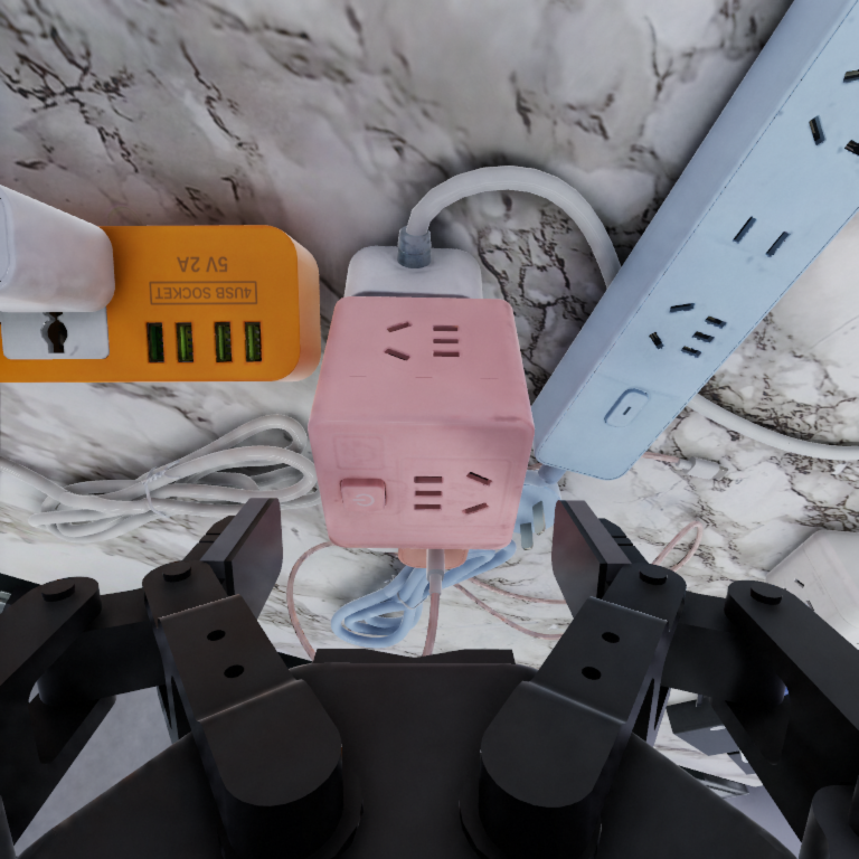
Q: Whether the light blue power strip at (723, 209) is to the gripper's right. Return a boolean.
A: true
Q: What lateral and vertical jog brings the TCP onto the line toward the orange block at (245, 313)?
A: 5 cm left and 6 cm up
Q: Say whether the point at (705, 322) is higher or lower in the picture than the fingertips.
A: higher
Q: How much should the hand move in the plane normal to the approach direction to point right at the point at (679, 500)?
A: 15 cm right and 5 cm down
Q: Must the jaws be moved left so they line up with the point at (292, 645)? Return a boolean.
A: true
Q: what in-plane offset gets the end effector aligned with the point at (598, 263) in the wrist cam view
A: 7 cm right and 7 cm up
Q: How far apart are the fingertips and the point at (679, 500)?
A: 22 cm
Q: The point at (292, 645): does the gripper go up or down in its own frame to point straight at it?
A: down
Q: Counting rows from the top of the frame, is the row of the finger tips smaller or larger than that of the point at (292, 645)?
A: smaller
